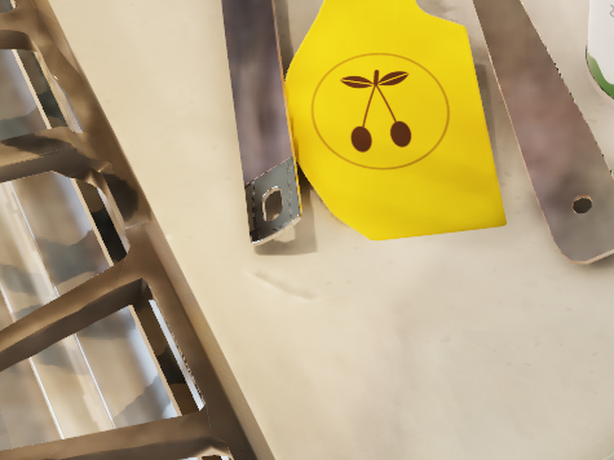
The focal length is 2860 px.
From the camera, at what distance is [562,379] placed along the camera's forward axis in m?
0.854

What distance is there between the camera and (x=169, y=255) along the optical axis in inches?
33.14

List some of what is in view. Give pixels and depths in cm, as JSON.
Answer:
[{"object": "yellow spatula", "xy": [378, 92], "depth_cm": 93.6}]

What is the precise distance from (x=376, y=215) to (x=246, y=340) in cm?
6.8

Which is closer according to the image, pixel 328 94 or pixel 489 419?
pixel 489 419

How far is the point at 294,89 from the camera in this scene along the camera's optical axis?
0.937 meters

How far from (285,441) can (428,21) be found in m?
0.182

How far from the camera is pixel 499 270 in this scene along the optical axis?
2.922 ft

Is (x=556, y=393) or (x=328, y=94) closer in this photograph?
(x=556, y=393)

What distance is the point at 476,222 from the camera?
35.67 inches

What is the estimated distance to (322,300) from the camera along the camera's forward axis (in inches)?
34.72

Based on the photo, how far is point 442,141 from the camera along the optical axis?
0.924m

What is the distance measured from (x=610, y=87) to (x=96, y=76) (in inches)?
6.78

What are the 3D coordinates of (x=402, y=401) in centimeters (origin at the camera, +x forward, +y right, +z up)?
(84.8, 2.8, -5.1)

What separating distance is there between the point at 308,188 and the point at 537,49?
9.2cm

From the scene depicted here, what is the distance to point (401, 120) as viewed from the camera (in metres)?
0.929

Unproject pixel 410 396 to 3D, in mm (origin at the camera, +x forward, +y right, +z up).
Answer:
(850, 31, -49)
